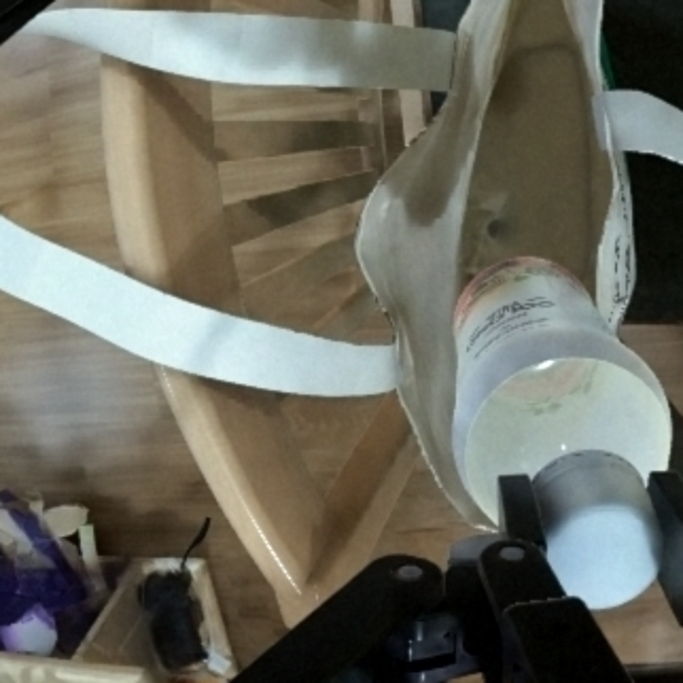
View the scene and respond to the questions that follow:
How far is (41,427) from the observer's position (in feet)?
4.50

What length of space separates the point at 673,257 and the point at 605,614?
0.94 meters

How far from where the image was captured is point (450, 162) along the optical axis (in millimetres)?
431

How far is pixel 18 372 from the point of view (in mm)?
1346

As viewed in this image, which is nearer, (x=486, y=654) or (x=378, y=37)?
(x=486, y=654)

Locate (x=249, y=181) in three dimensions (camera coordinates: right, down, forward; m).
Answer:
(-0.161, -0.271, 1.167)

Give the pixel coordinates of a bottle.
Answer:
(541, 376)

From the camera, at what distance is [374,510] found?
1.407ft

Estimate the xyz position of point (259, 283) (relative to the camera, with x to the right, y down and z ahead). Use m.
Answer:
(-0.046, -0.033, 0.390)

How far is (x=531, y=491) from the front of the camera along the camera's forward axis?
0.479 feet

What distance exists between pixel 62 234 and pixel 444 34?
110.1 cm

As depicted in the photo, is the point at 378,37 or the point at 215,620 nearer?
the point at 378,37

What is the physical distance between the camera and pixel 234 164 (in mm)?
1163

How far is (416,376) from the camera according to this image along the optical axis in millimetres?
398

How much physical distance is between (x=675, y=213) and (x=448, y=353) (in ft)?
1.17

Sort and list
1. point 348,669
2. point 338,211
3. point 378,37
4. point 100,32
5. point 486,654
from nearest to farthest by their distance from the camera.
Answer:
point 348,669 < point 486,654 < point 100,32 < point 378,37 < point 338,211

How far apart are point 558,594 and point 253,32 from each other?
9.60 inches

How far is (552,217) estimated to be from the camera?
2.219 ft
